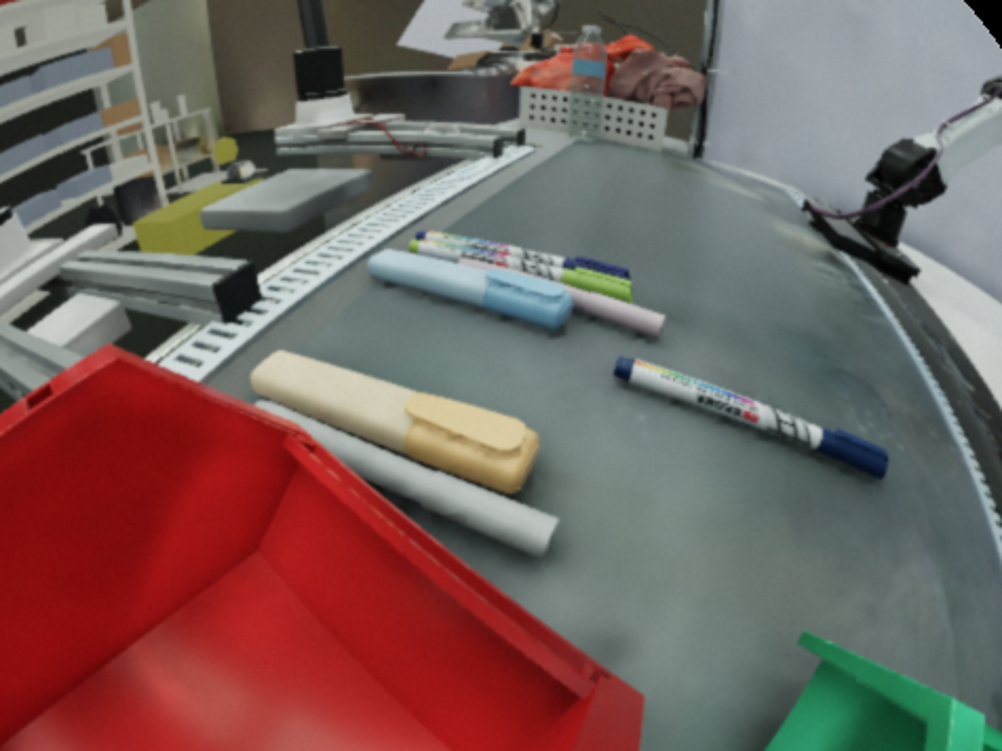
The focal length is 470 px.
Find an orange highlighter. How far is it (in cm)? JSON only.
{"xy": [378, 418], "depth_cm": 16.1}
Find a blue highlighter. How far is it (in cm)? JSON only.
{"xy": [501, 298], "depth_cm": 22.4}
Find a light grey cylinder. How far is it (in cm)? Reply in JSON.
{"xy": [471, 498], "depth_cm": 13.8}
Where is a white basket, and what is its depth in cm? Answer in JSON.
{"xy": [625, 138], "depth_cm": 67.4}
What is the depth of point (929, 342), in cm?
25.1
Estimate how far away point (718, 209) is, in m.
0.416
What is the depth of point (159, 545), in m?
0.108
